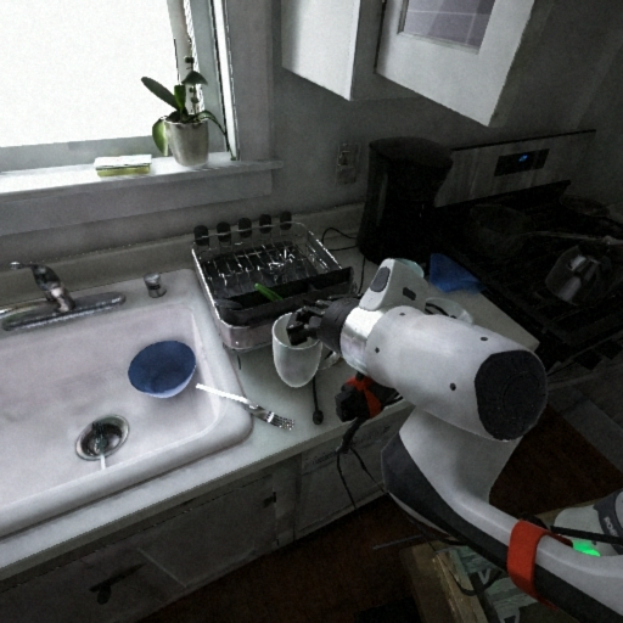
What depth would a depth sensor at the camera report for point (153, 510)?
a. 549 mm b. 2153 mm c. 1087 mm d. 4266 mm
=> a
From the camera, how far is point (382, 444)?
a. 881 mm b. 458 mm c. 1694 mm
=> a
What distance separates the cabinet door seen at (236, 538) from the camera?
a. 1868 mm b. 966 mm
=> b
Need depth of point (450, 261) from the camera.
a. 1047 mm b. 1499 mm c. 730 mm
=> a
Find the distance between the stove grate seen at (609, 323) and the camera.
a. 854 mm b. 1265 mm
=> a
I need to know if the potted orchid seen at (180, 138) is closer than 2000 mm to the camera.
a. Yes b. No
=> a
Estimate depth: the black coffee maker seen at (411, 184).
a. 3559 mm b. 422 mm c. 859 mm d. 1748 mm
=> c
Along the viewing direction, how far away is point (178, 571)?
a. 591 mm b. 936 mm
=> b
